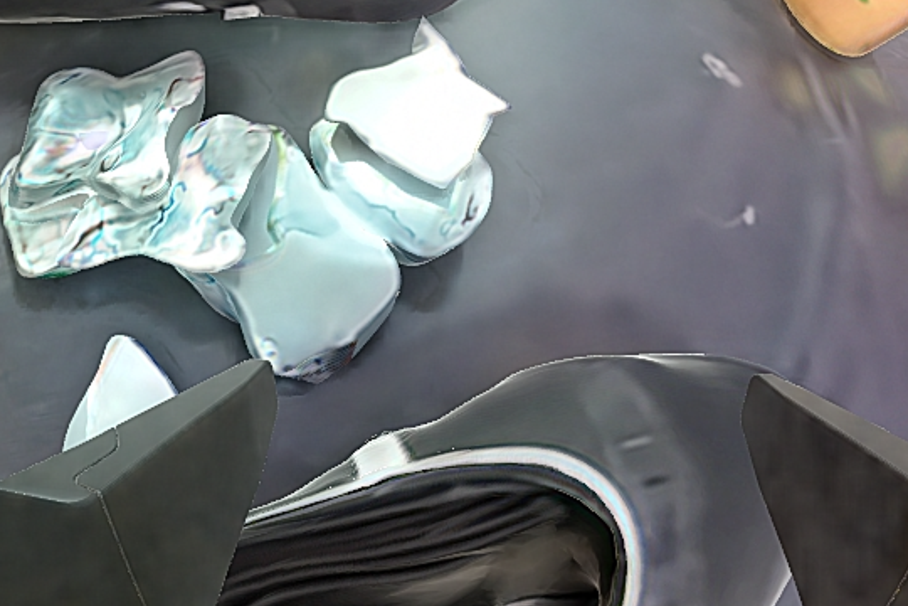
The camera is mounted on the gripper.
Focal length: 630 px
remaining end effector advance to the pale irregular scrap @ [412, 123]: 15 centimeters
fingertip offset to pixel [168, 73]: Left 12 centimeters, up 6 centimeters, forward 14 centimeters
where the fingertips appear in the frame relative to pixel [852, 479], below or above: Above
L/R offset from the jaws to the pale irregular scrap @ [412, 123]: Left 3 centimeters
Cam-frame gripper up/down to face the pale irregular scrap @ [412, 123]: Up
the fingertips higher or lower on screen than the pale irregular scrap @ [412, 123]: Lower
